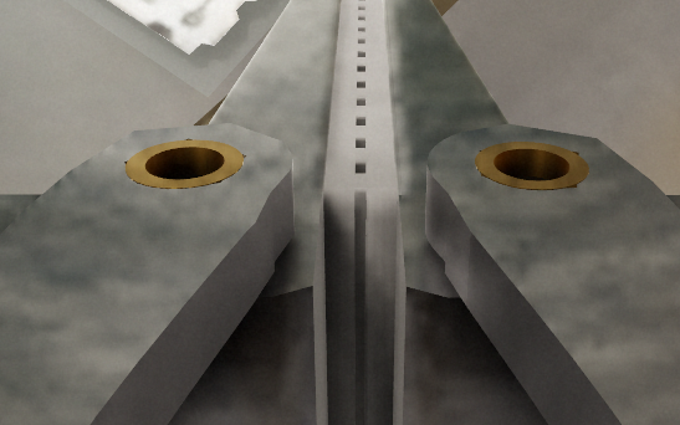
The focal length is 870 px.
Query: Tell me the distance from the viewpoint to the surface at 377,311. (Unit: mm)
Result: 59
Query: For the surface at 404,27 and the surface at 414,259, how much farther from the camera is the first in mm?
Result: 38
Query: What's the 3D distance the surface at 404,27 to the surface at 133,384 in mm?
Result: 60
